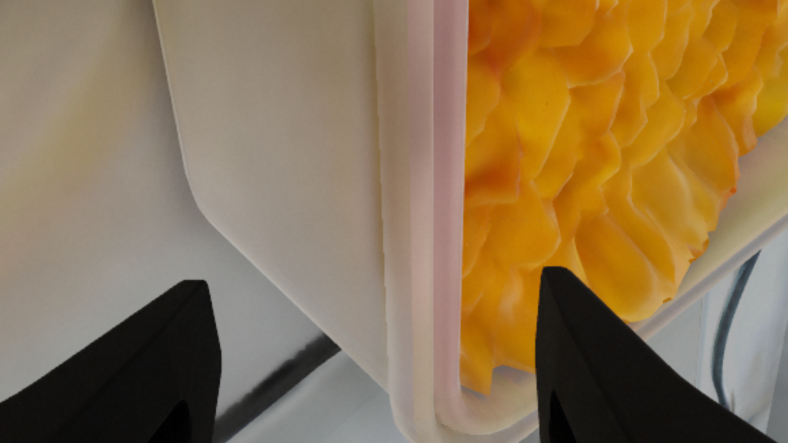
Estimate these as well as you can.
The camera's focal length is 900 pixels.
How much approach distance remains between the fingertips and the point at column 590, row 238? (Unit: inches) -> Still 3.7 inches.
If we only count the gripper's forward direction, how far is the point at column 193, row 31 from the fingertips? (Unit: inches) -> 3.7 inches in the pointing direction.
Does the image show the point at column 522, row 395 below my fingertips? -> Yes.
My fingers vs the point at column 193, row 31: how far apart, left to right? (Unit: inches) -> About 1.7 inches left.
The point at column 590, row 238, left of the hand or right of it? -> The answer is right.
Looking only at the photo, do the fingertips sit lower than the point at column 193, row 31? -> Yes.
